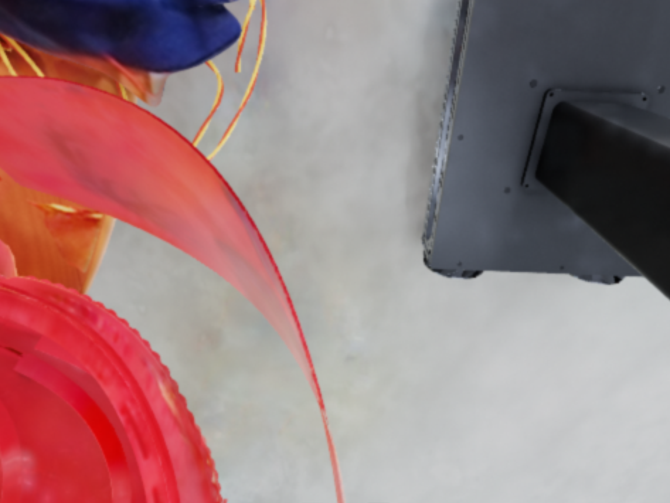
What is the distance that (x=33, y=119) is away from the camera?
17.5 centimetres

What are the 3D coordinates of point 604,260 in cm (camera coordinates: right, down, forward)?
(56.4, 2.1, 91.0)

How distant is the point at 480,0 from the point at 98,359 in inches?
28.71

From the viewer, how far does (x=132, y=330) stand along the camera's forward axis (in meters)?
0.275

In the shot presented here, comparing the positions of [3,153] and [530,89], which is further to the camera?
[530,89]

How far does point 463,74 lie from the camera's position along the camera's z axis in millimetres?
755

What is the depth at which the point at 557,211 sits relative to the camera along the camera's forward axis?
0.863m

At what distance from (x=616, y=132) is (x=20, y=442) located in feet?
2.696

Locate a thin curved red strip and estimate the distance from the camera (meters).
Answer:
(104, 176), 0.196 meters

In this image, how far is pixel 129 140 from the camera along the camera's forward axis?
154 millimetres

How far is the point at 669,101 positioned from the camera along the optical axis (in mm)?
765

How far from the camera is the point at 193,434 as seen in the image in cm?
24.3

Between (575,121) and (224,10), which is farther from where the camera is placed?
(575,121)

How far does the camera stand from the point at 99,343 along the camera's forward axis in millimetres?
262

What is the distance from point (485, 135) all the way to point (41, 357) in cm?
73.2

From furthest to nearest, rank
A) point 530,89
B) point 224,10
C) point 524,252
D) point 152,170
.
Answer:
point 524,252
point 530,89
point 224,10
point 152,170

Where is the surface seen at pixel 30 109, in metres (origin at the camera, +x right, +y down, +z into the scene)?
(-0.112, -0.051, 0.170)

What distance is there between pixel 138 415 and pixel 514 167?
0.770 meters
